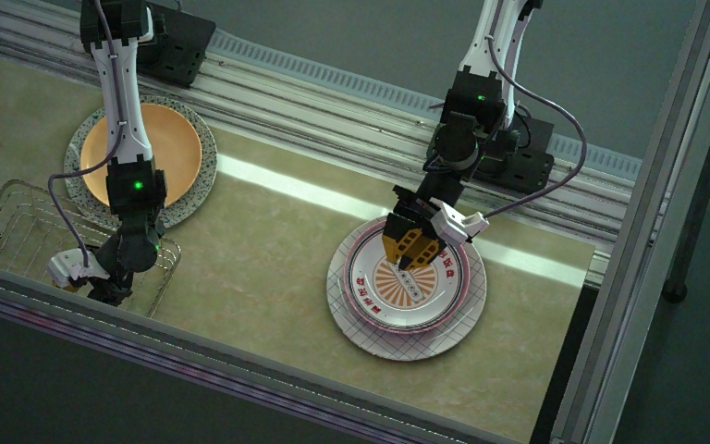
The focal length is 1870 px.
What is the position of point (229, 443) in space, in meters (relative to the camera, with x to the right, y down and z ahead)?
(-0.133, 0.235, 1.977)

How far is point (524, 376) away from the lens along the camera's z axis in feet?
9.407

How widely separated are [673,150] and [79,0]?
1.372 metres

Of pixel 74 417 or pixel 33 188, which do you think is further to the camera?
pixel 33 188

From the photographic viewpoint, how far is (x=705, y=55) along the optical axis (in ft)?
6.397

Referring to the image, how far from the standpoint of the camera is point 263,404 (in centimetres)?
182.1

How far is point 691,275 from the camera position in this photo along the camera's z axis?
148.31 inches

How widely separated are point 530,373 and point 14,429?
904 mm

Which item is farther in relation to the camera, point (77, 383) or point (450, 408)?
point (450, 408)

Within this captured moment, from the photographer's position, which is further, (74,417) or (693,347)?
(693,347)

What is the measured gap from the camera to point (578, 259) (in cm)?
294.5

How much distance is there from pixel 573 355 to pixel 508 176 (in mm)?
304

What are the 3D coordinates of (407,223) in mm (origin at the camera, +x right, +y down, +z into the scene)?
(72, 2, 2556)

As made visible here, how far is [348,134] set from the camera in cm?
305.9

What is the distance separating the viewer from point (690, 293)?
375.0 cm

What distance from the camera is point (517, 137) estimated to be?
2.878m

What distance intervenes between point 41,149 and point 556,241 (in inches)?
33.76
